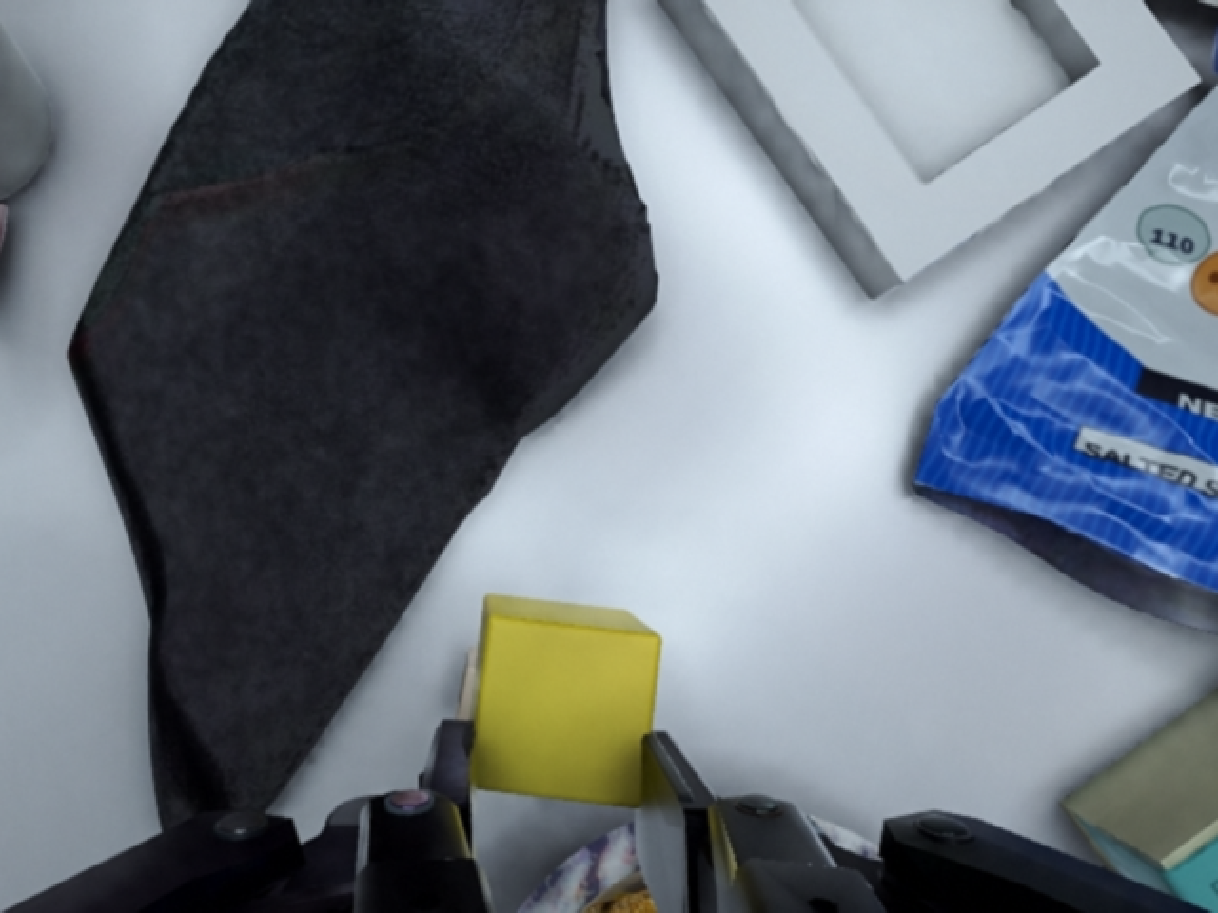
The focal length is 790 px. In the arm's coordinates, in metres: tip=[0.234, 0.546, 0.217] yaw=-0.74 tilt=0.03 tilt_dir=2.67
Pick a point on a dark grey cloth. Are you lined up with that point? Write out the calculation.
Dark grey cloth: pixel (345, 233)
Spot straight below the gripper: (537, 641)
Offset right in the picture ≈ -0.062 m
Offset up in the picture ≈ 0.133 m
Picture right, in the arm's axes = (cos(yaw), sin(yaw)) = (cos(-0.74), sin(-0.74)) = (0.738, -0.674)
Picture up, in the arm's axes = (-sin(yaw), cos(yaw)) = (0.674, 0.738)
Move = offset right × picture right + offset up × picture up = -0.062 × (0.738, -0.674) + 0.133 × (0.674, 0.738) = (0.044, 0.140) m
New position = tip + move = (0.234, 0.546) + (0.044, 0.140) = (0.278, 0.686) m
Distance to move = √(0.044² + 0.140²) = 0.147 m
Lined up (within 0.02 m)? 0.147 ≥ 0.02, so no
